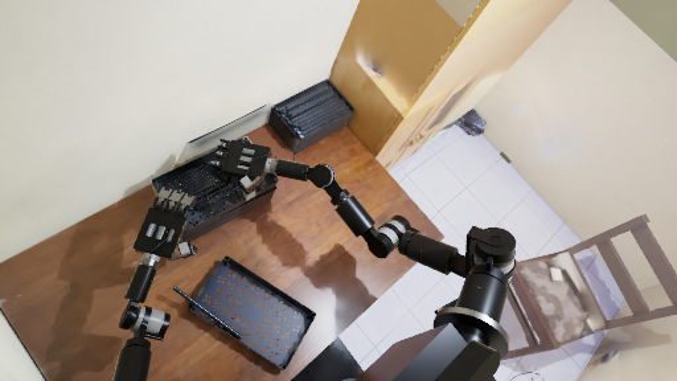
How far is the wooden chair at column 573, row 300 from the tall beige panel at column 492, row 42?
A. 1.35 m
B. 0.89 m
A
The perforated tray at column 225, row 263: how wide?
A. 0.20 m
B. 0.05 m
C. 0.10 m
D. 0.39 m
A
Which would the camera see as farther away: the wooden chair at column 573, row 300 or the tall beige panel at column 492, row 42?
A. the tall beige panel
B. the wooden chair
B
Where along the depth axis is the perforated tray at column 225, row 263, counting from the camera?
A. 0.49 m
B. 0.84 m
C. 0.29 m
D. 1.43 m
D
